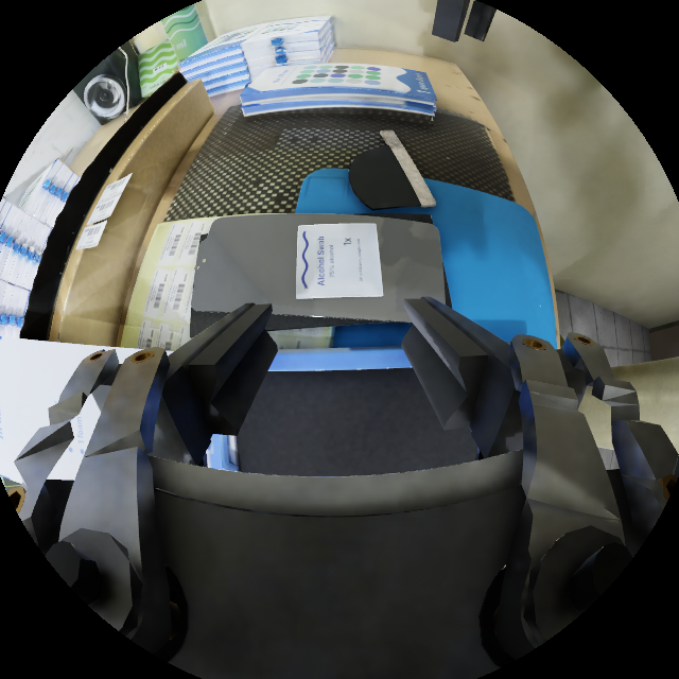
> is the white alcohol swab packet seen at <323, 255> over 10 centimeters wide
1) Yes 2) No
2
> So how far away from us is the glossy grey rectangular sheet seen at <234, 257> in this picture?
1) 15.2 centimeters 2) 31.7 centimeters 3) 66.1 centimeters
1
> The black rectangular sheet seen at <280, 324> — depth?
1) 14.7 centimeters 2) 7.5 centimeters
1
